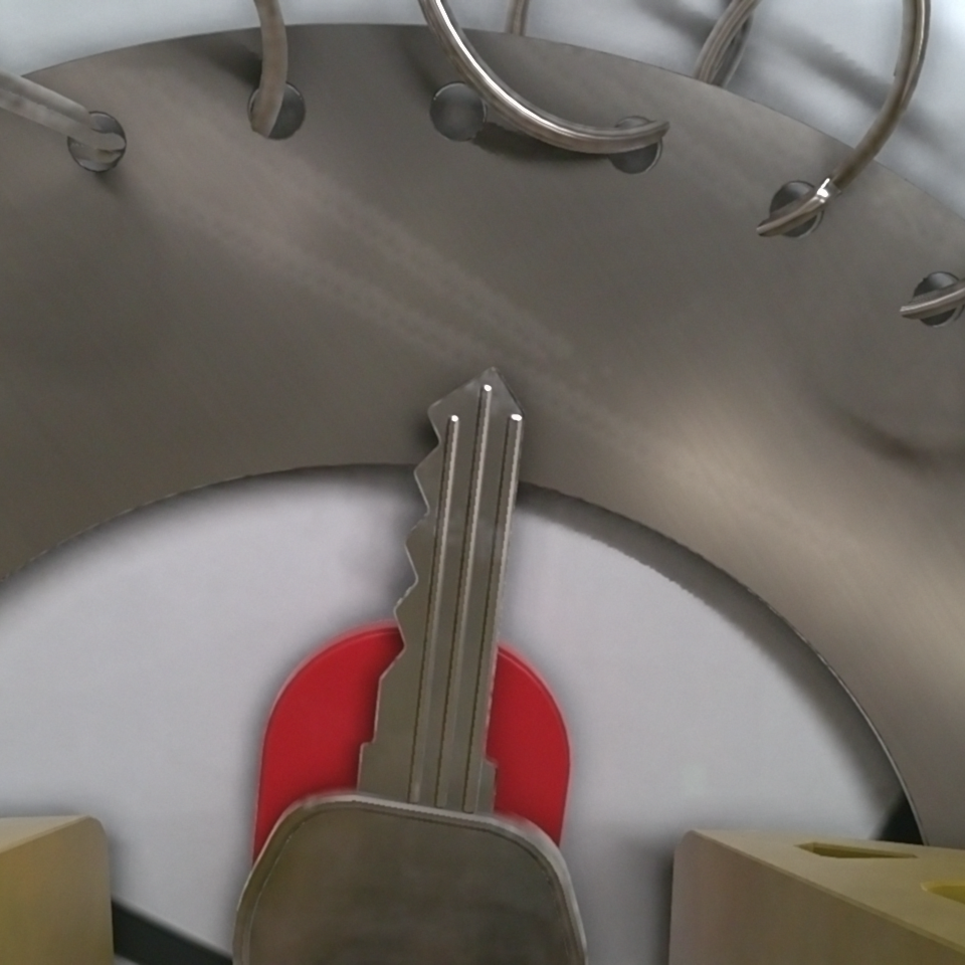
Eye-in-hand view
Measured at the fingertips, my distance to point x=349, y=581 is 23 mm.
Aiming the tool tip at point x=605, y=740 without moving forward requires 16 mm right and 9 mm up.
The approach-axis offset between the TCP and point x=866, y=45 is 7 mm.
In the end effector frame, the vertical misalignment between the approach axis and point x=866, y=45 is 59 mm up.
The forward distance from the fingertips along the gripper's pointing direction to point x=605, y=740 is 6 mm.
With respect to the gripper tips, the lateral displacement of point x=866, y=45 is 32 mm right.
